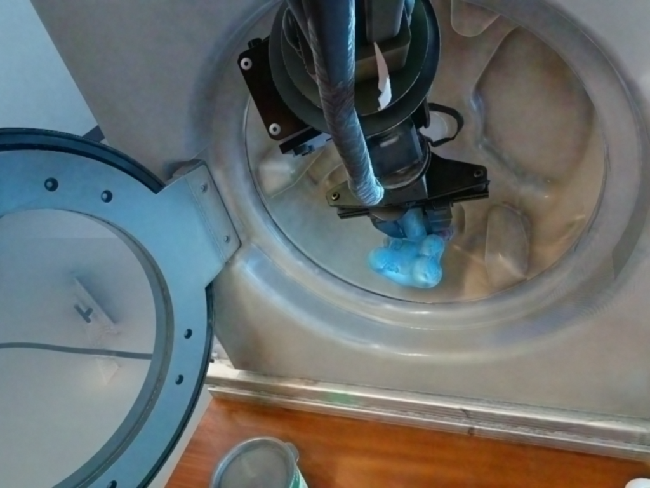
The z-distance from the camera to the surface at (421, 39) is 14.3 cm.
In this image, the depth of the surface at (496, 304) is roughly 36.8 cm.
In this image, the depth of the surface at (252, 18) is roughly 27.1 cm.
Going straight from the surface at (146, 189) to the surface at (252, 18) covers 11.8 cm.
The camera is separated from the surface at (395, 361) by 39.6 cm.
